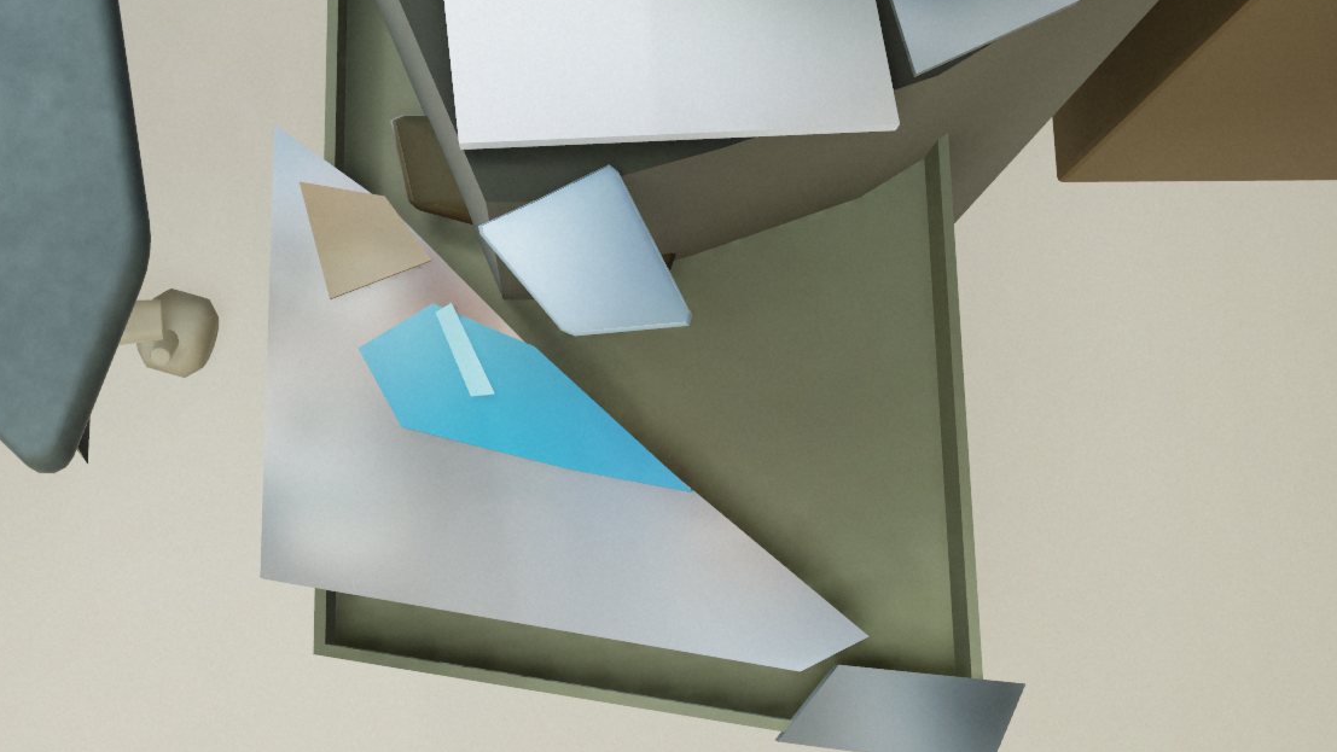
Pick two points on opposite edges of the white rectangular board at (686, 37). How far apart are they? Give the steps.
Physical size ≈ 16.1 cm
Edges: (450, 56), (880, 22)
Apparent size = √((880 - 450)² + (56 - 22)²) = 431 px
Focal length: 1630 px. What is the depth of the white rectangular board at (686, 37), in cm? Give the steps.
Distance from the camera = focal length · physical size / apparent size = 1630 · 16.1 / 431 = 60.9 cm
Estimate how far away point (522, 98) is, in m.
0.598
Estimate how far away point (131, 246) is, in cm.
54.1
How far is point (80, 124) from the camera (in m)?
0.547
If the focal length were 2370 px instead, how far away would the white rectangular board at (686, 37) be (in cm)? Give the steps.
Distance from the camera = focal length · physical size / apparent size = 2370 · 16.1 / 431 = 88.5 cm
